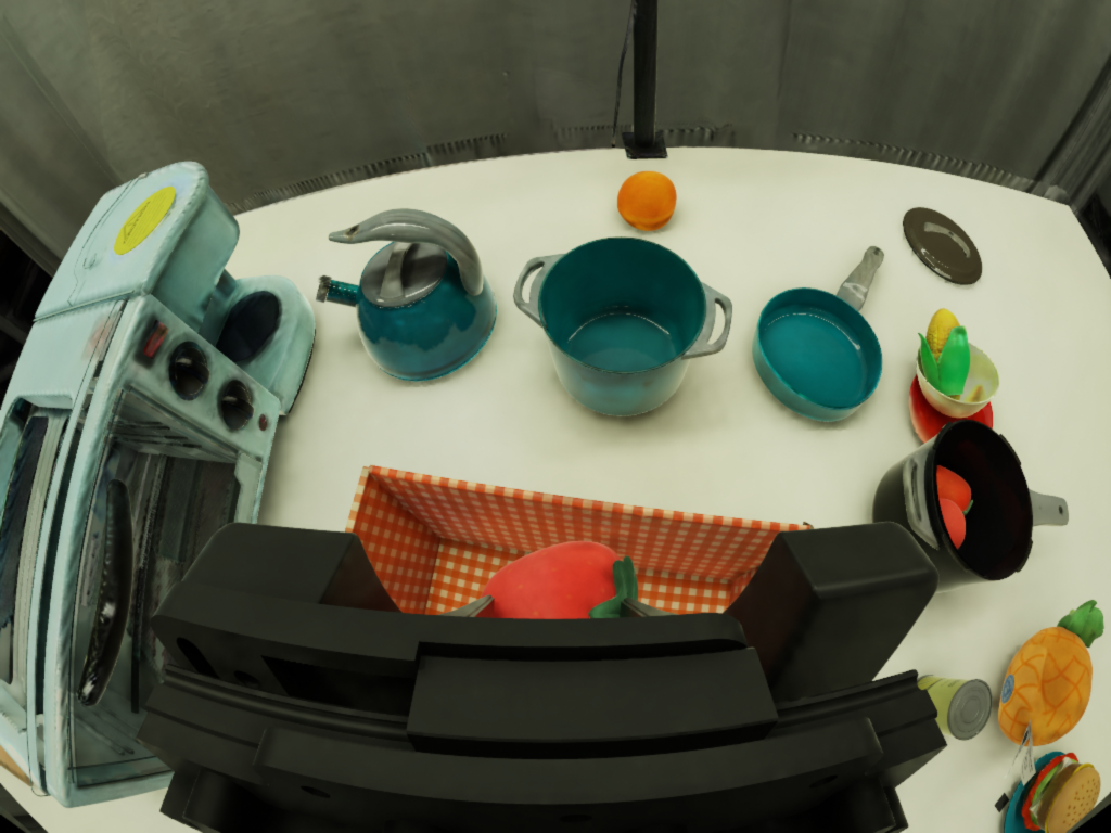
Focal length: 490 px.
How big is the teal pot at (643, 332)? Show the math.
Real span ≈ 12.4 cm
Edge pixels: (565, 253), (681, 381)
Span in the image = sqrt((681 - 565)^2 + (381 - 253)^2) = 173 px
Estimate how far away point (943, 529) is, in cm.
23.0
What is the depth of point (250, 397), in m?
0.331
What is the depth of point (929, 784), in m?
0.230
